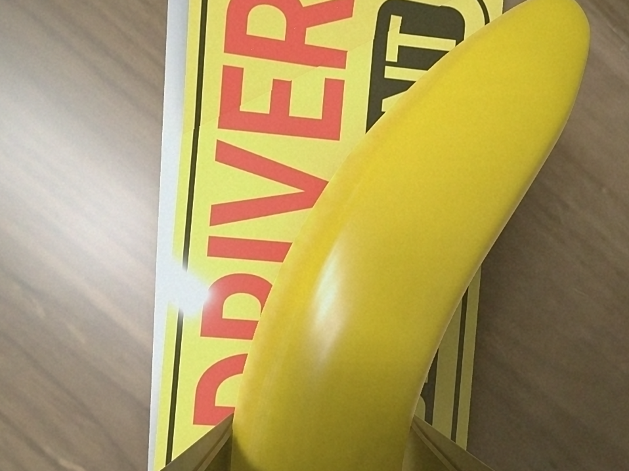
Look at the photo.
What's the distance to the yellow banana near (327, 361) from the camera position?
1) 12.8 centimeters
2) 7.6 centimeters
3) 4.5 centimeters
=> 2)
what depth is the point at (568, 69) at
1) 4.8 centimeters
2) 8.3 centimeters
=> 2)
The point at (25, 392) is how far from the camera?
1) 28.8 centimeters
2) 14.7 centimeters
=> 2)
